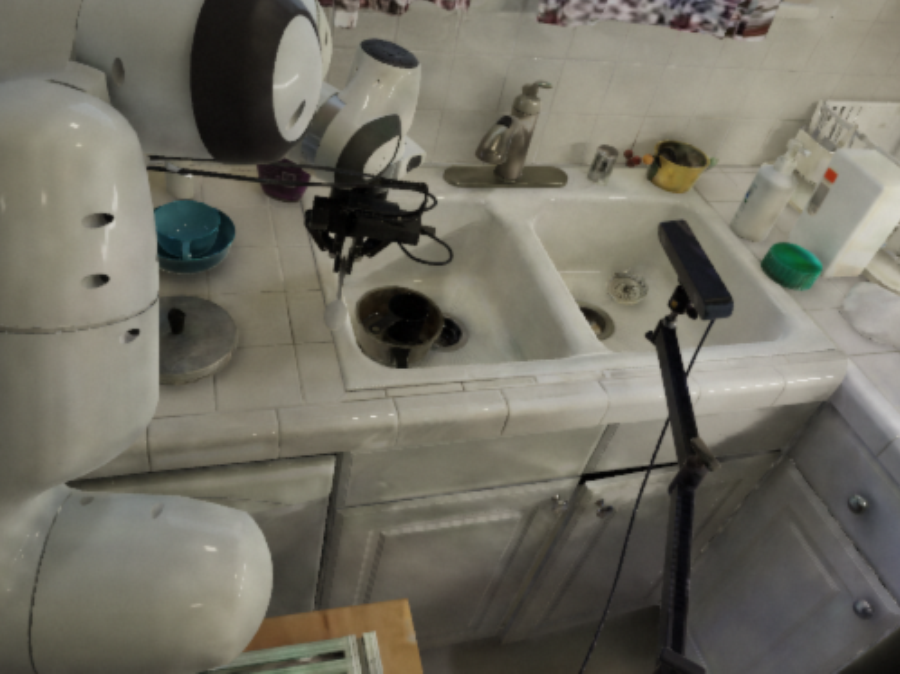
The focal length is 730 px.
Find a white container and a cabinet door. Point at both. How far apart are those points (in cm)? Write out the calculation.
White container: pixel (841, 226), depth ≈ 132.2 cm
Cabinet door: pixel (494, 541), depth ≈ 128.0 cm
Gap in the image plane ≈ 84.7 cm
Depth gap = 132.2 - 128.0 = 4.2 cm
Total distance = sqrt(gap in the image plane^2 + depth gap^2) = sqrt(84.7^2 + 4.2^2) = 84.8 cm
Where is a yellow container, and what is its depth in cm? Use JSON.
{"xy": [680, 172], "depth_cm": 147.9}
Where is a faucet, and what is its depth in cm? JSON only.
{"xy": [519, 132], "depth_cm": 129.3}
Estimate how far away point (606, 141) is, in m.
1.521
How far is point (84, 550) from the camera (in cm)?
42.0
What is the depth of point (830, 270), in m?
1.358
